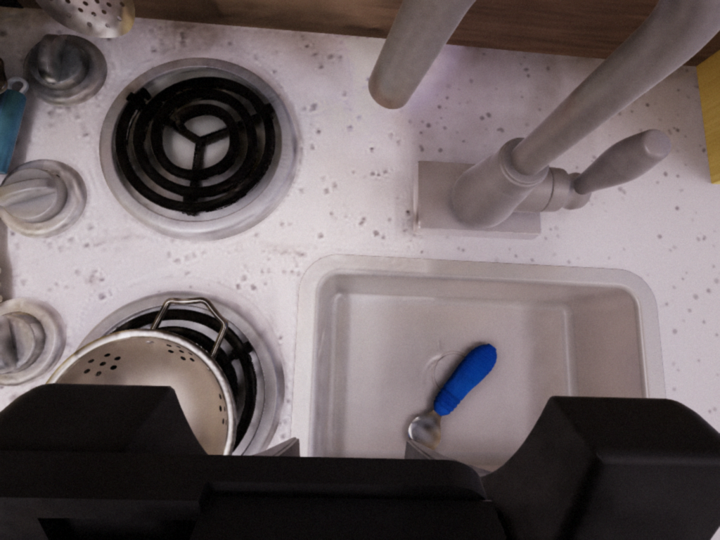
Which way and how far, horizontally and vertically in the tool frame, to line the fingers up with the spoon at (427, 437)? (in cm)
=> Move 5.9 centimetres right and 12.1 centimetres down.
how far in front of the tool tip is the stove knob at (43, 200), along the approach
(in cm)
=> Roughly 12.7 centimetres ahead of the tips.
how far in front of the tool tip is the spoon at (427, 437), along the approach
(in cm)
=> Roughly 11.0 centimetres ahead of the tips.
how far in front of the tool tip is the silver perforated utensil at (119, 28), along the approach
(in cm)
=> Roughly 13.9 centimetres ahead of the tips.
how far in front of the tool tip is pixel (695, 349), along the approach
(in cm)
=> Roughly 11.1 centimetres ahead of the tips.
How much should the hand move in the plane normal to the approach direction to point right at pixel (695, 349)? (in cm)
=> Move the gripper 25.1 centimetres right and 3.4 centimetres down.
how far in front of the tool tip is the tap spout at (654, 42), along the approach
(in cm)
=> Roughly 2.1 centimetres ahead of the tips.
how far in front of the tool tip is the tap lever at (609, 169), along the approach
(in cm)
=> Roughly 9.1 centimetres ahead of the tips.
